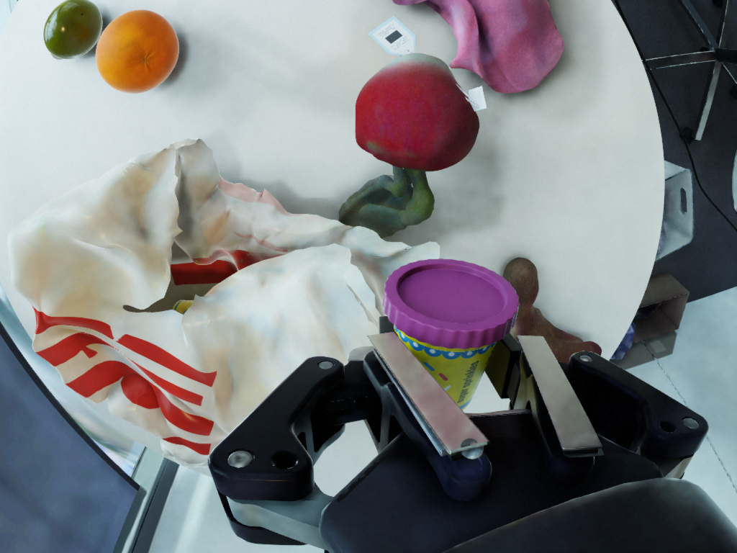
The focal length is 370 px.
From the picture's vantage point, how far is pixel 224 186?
0.293 metres

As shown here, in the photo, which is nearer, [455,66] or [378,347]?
[378,347]

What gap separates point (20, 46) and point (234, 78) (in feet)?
1.033

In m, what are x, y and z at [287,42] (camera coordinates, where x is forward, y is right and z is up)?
(0.269, -0.070, 0.202)

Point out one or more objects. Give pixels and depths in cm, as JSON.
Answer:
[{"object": "plush radish", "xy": [437, 130], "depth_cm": 20.4}, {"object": "green fruit", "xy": [78, 36], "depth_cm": 21.2}, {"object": "orange", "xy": [128, 60], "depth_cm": 21.4}]

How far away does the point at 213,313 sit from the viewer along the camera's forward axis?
27.1 cm

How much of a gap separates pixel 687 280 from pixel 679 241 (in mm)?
426

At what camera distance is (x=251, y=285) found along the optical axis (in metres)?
0.256

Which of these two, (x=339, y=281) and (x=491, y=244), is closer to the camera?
(x=339, y=281)

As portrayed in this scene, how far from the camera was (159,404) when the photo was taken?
35.6 centimetres

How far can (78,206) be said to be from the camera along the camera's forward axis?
0.621 ft

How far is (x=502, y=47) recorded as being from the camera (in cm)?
24.1

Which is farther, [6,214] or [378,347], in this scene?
[6,214]

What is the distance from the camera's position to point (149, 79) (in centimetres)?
24.0

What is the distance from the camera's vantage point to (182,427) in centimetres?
35.4

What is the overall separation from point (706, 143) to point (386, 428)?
164.1 centimetres

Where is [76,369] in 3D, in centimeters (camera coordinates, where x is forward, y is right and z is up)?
(30.0, -31.2, -10.0)

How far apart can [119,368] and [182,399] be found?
0.317ft
